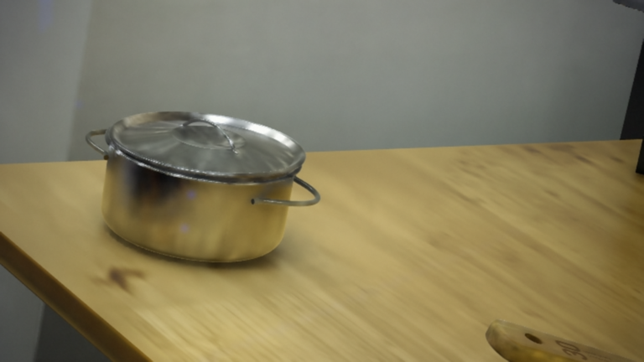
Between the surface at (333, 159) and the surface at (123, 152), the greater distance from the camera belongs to the surface at (333, 159).
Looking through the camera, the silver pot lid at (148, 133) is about 1.43 m away.
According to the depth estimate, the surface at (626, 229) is 1.60 m from the camera.
